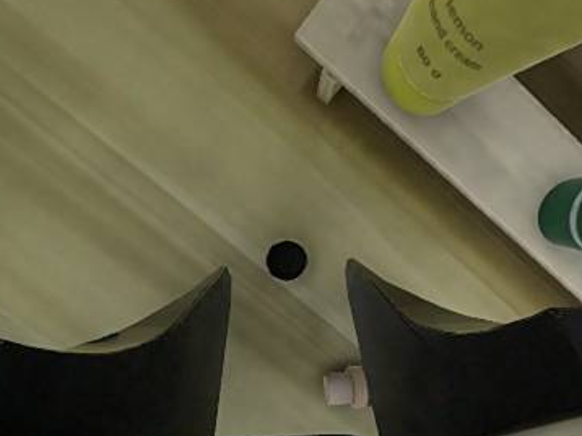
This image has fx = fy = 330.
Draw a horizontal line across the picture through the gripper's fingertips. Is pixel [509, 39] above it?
Yes.
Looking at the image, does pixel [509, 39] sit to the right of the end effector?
Yes.
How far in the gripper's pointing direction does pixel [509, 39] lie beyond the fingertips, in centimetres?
0.6 centimeters.
